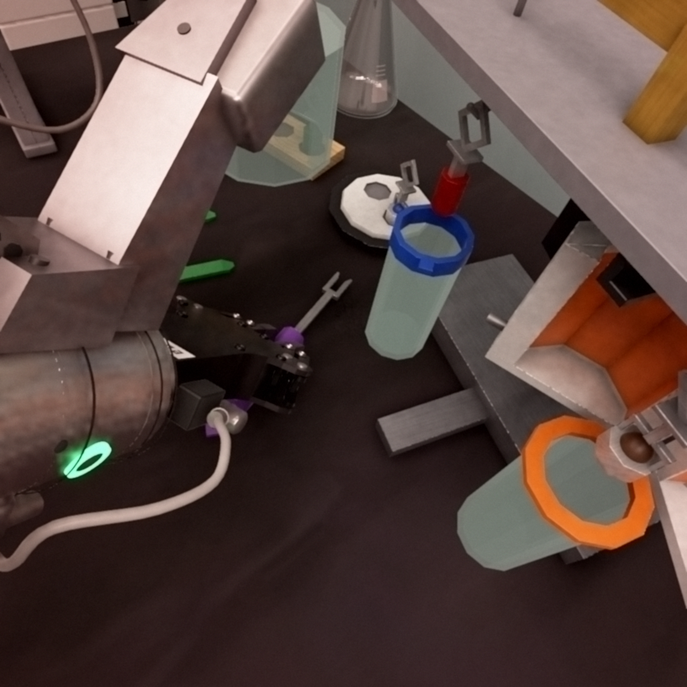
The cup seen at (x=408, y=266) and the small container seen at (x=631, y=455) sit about 14.8 cm from each other.
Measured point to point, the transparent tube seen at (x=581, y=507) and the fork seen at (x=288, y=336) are 19.8 cm apart.
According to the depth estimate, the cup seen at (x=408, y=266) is 27.4 cm from the camera.
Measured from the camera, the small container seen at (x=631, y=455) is 17.6 cm away.
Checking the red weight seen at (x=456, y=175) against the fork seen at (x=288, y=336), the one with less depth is the red weight.
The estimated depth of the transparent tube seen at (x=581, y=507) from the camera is 24.1 cm.
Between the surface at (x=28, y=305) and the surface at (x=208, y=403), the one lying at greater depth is the surface at (x=208, y=403).
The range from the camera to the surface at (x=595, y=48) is 17.3 cm.
